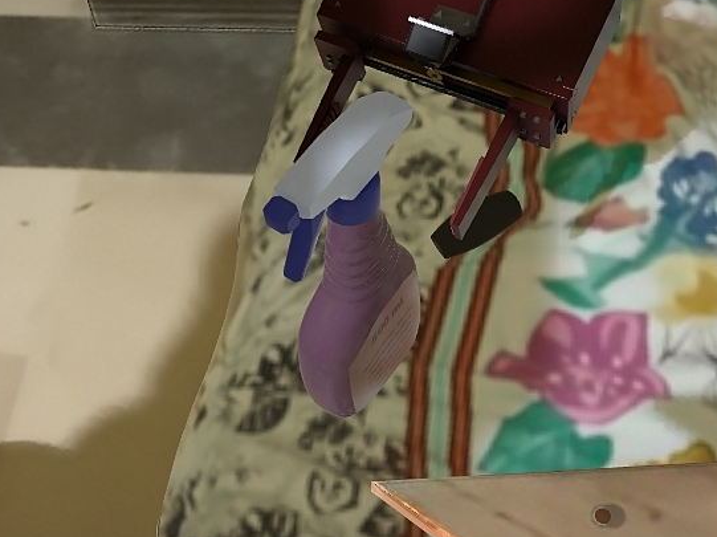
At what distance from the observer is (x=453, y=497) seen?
1.340 feet

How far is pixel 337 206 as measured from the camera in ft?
1.90

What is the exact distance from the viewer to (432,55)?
0.61 m

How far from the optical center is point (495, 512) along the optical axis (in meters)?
0.41

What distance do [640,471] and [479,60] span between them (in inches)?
11.63

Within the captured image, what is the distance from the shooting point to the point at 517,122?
630 millimetres

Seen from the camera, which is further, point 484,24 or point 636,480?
point 484,24

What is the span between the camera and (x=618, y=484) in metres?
0.41

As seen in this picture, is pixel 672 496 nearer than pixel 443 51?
Yes

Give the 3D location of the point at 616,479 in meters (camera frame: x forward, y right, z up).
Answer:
(0.412, 0.096, -0.078)

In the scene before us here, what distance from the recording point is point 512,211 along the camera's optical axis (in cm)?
80.1

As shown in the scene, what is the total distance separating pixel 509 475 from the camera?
41.3cm

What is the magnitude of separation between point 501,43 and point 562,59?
0.119 ft

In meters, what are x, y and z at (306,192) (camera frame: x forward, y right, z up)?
(0.532, -0.025, 0.036)

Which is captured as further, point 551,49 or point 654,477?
point 551,49

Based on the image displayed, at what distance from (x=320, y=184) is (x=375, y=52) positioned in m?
0.16

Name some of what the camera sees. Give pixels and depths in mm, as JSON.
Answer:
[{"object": "purple spray bottle", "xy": [378, 336], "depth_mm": 677}]

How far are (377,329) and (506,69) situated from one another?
17.2cm
